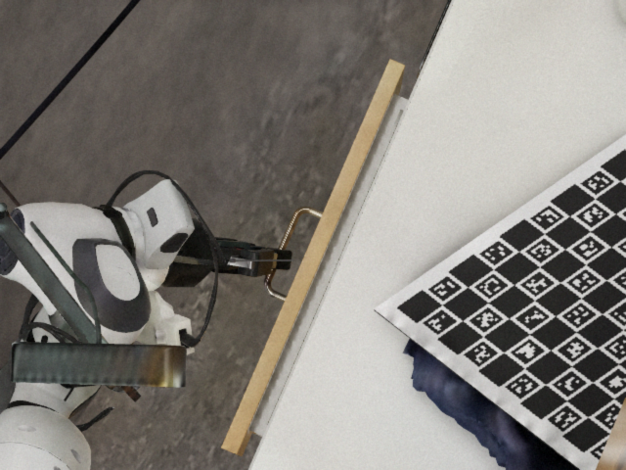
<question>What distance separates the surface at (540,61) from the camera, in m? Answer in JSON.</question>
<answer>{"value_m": 2.32}</answer>
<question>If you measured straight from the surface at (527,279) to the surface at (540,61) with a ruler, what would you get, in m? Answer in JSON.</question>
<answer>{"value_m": 0.24}</answer>
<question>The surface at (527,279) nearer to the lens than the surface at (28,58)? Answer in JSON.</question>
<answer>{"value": true}</answer>
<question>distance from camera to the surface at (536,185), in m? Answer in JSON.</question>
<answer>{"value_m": 2.31}</answer>
